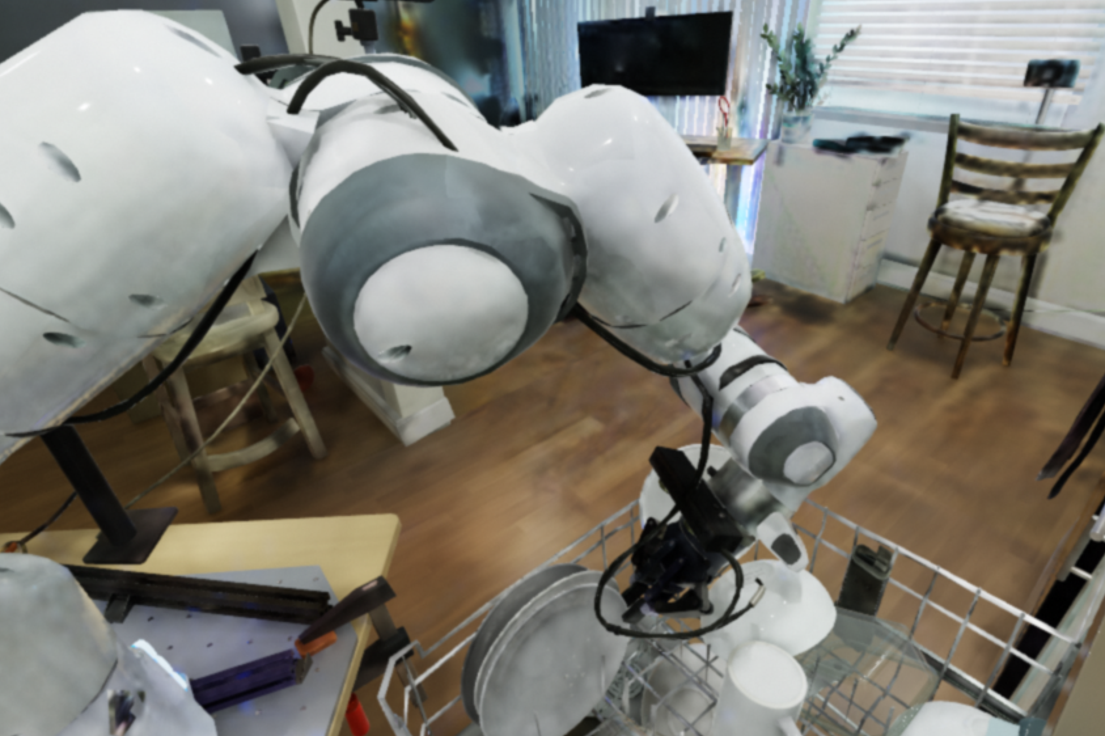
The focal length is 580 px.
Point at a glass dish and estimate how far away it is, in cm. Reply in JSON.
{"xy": [855, 681], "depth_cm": 58.0}
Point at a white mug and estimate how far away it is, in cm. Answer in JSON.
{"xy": [752, 710], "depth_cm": 57.3}
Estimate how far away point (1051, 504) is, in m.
1.75
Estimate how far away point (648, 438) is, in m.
2.06
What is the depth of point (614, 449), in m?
2.01
